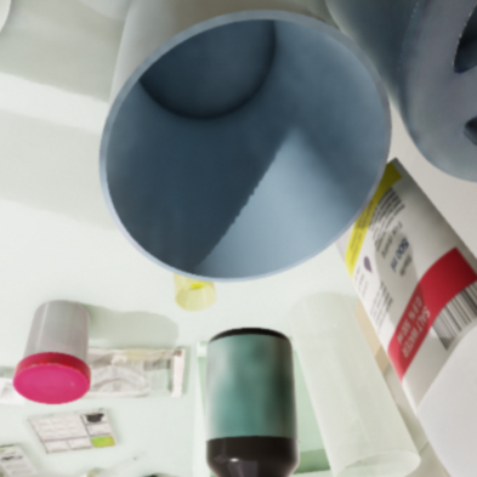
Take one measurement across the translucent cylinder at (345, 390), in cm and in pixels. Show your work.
Real size: about 5.1 cm
Edges: (312, 406), (382, 374)
Apparent size = sqrt((382 - 312)^2 + (406 - 374)^2) = 77 px
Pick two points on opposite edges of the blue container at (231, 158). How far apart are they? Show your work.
Real size: about 8.4 cm
Edges: (110, 97), (389, 153)
Apparent size = sqrt((389 - 110)^2 + (153 - 97)^2) = 285 px
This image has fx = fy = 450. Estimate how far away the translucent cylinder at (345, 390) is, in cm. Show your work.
Depth = focal length * real size / apparent size = 450 * 5.1 / 77 = 29.8 cm
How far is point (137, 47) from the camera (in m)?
0.125
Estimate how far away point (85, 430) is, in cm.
44.6
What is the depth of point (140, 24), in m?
0.142
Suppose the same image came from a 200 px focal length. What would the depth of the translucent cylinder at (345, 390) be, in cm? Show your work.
Depth = focal length * real size / apparent size = 200 * 5.1 / 77 = 13.2 cm
